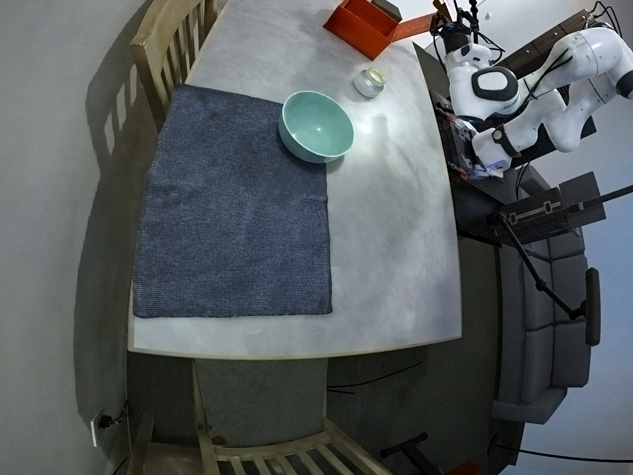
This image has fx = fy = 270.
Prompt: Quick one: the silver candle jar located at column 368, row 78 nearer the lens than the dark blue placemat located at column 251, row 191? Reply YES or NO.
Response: NO

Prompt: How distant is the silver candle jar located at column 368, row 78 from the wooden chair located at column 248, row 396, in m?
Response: 0.906 m

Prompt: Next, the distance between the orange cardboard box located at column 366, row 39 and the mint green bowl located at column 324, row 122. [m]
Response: 0.412 m

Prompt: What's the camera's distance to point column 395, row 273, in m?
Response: 0.566 m

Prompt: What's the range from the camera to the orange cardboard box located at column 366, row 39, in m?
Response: 0.673 m

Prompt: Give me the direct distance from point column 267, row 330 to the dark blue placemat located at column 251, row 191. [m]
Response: 0.233 m

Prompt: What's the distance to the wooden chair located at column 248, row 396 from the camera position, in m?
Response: 0.642 m

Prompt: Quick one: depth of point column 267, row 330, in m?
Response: 0.416 m

